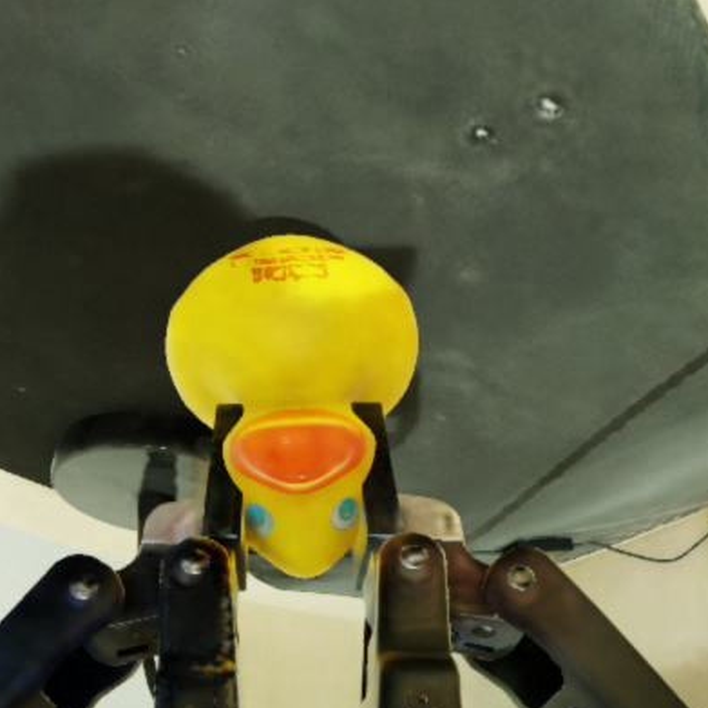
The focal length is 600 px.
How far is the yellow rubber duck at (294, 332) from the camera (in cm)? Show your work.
True size ~ 5.4 cm
Edges: (241, 490), (326, 240)
Size in the image = sqrt((326 - 241)**2 + (490 - 240)**2) = 264 px
Depth = focal length * true size / size in the image = 600 * 5.4 / 264 = 12.3 cm
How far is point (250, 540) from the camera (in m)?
0.115
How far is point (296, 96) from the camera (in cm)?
15.3
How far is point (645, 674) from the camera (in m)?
0.072
